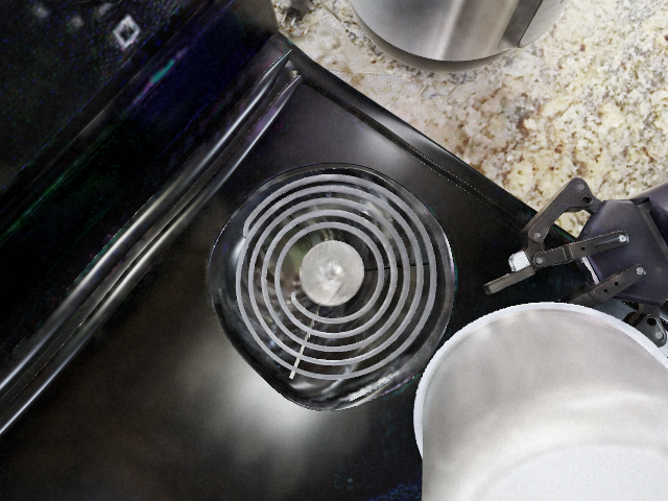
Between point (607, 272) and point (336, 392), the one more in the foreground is point (607, 272).
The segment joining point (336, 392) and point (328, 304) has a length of eight centimetres.
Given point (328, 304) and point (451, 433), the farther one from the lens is point (328, 304).
